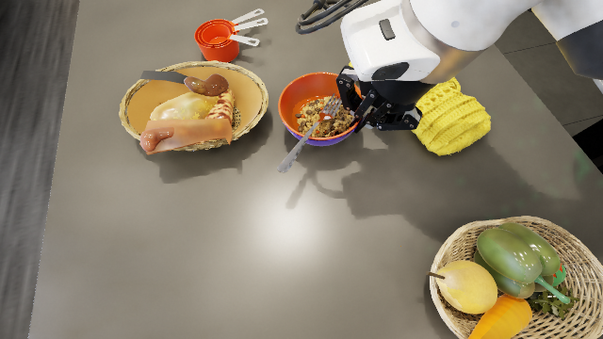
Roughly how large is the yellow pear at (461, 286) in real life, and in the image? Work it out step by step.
Actual span ≈ 6.4 cm
Edge pixels: (445, 299), (485, 269)
Apparent span = √((485 - 445)² + (299 - 269)²) = 50 px
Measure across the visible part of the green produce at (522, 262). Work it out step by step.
Actual span ≈ 8.9 cm
Edge pixels: (519, 298), (527, 227)
Apparent span = √((527 - 519)² + (298 - 227)²) = 71 px
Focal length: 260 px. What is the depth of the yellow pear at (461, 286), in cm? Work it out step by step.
Depth = focal length · actual span / apparent span = 260 · 6.4 / 50 = 33.3 cm
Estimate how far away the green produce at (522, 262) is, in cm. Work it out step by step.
Depth = focal length · actual span / apparent span = 260 · 8.9 / 71 = 32.6 cm
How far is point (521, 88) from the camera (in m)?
0.551
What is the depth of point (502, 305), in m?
0.337
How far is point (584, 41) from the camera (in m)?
0.200
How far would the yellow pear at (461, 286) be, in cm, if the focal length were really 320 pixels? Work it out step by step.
Depth = focal length · actual span / apparent span = 320 · 6.4 / 50 = 41.0 cm
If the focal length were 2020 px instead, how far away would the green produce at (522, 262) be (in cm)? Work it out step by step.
Depth = focal length · actual span / apparent span = 2020 · 8.9 / 71 = 253.2 cm
